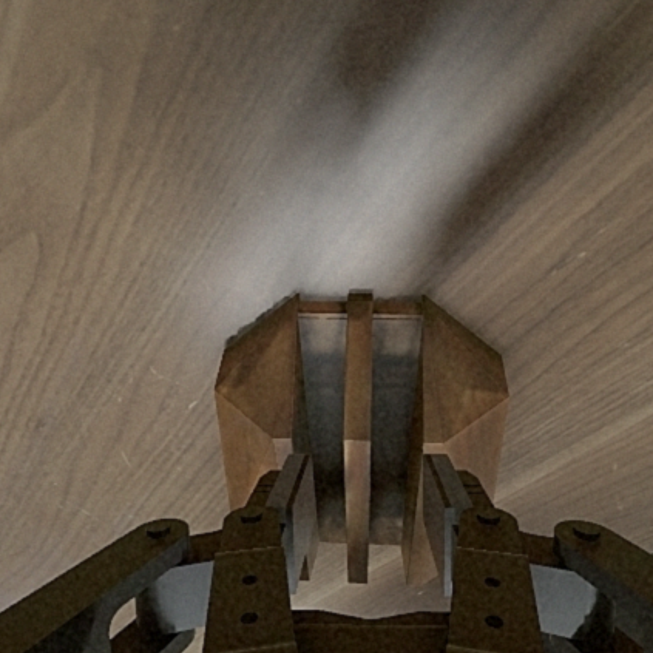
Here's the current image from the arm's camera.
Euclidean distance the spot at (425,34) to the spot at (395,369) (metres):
0.121
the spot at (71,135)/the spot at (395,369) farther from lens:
spot at (395,369)
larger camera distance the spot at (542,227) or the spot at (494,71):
spot at (542,227)
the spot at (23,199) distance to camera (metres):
0.188
